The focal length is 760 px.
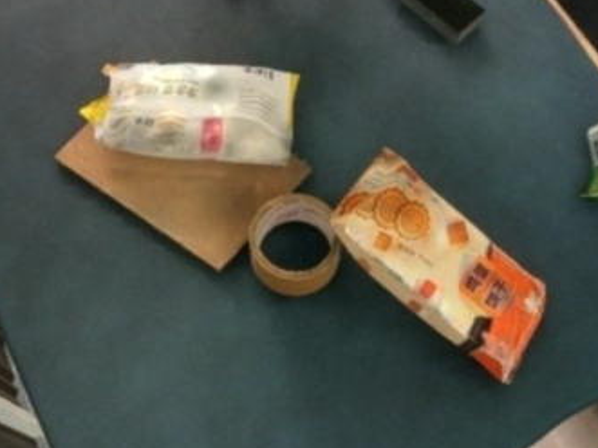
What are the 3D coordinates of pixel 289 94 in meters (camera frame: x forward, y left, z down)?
(0.828, 0.009, -0.139)

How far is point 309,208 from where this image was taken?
0.759 meters

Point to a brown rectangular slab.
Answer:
(228, 205)

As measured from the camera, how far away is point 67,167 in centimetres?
80.7

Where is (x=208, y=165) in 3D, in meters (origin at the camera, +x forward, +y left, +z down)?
(0.806, 0.093, -0.061)

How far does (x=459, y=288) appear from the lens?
70.8cm

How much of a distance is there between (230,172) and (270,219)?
75mm

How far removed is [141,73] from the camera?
816 millimetres

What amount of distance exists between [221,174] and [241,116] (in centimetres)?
6.3

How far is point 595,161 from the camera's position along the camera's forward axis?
2.685 ft

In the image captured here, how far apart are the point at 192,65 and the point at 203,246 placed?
0.657 feet

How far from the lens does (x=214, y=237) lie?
77.4 cm

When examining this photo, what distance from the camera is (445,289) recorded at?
0.705 meters

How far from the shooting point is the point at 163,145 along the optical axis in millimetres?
789
